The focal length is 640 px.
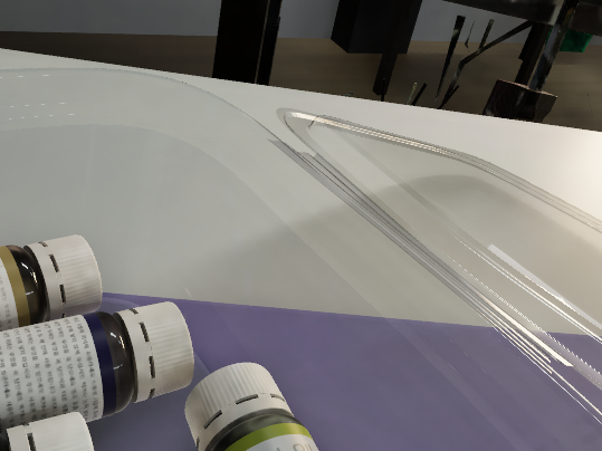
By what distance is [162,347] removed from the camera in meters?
0.145

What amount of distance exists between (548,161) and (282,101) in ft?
0.458

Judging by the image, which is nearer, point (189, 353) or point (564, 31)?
point (189, 353)

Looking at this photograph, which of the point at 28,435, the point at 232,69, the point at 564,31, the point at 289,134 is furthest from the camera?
the point at 232,69

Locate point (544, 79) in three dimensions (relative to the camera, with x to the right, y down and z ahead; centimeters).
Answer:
(19.1, -11.4, 50.2)

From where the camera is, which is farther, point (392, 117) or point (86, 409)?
point (392, 117)

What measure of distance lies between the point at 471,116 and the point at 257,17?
639mm

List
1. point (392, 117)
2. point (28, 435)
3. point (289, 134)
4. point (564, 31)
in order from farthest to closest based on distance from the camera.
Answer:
point (564, 31), point (392, 117), point (289, 134), point (28, 435)

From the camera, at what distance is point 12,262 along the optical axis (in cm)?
15.2

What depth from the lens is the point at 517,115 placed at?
20.18 inches

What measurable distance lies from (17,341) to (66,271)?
0.090ft

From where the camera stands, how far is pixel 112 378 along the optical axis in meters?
0.138

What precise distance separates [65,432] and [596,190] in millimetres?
273

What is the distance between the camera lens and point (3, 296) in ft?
0.487

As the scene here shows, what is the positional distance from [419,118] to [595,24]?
26.0 cm

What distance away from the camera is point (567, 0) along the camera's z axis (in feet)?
1.559

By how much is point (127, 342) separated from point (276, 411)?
0.037 m

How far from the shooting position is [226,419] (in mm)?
132

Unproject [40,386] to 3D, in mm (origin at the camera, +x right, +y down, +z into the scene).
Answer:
(-53, 33, 130)

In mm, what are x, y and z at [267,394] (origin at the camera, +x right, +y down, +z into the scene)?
(-7, 36, 137)

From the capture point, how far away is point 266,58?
1484 mm

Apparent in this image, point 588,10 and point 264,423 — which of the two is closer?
point 264,423

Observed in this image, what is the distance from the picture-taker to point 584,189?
12.18 inches
